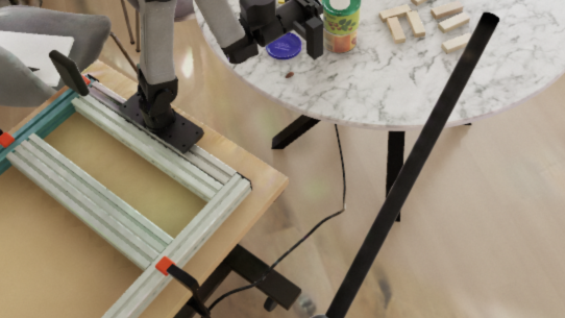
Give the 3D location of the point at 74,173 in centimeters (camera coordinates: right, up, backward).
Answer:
(-43.5, -3.0, -122.1)

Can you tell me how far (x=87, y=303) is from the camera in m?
1.095

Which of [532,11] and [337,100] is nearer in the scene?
[337,100]

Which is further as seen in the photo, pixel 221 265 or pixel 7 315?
pixel 221 265

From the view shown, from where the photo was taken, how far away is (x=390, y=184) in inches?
74.46

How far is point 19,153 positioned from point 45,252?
240 millimetres

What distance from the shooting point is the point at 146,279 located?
1075 millimetres

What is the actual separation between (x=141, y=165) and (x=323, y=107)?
1.363 ft

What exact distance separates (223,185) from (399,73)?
477 mm

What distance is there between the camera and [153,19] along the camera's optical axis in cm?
100.8

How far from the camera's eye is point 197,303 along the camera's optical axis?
46.25 inches

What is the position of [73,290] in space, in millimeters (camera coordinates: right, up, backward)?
(-395, -248, -1112)

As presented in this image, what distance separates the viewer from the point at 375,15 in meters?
1.419

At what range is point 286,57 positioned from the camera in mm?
1352

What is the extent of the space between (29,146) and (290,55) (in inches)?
24.09

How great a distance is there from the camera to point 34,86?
1585mm

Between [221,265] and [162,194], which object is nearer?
[162,194]
